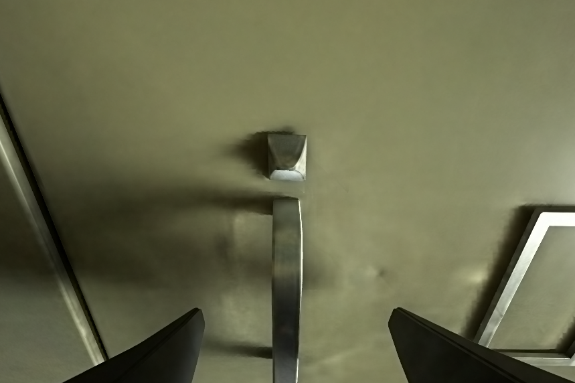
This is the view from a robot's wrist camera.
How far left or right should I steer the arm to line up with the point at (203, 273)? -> Left: 0.040 m.
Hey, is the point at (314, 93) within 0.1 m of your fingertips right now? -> Yes.
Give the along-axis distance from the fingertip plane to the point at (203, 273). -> 0.016 m.
